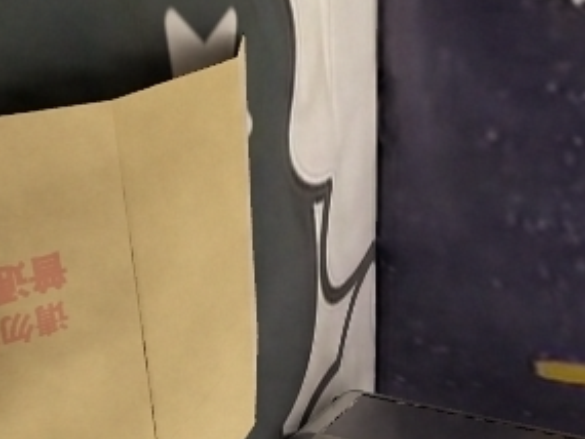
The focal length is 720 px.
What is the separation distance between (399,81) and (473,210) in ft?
0.256

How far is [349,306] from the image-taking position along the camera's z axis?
390 millimetres

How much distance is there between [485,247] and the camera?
39.0 cm

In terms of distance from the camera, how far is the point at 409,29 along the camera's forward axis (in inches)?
14.27

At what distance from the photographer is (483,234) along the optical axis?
0.389 m

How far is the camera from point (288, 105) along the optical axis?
279 millimetres

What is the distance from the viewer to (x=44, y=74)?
157mm

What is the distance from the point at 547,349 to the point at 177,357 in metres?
0.279

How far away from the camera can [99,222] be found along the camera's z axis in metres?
0.137

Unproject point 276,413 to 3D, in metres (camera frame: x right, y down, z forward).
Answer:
(-0.007, 0.085, 0.305)

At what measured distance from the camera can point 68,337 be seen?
5.44 inches

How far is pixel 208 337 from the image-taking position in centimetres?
17.9

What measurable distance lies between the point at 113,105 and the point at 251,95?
11.8 centimetres

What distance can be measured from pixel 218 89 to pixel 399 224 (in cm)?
25.1

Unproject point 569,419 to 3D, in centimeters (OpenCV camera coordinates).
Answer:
(15.9, 11.5, 39.8)

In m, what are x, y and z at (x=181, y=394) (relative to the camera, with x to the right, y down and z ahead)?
(-0.026, 0.042, 0.168)
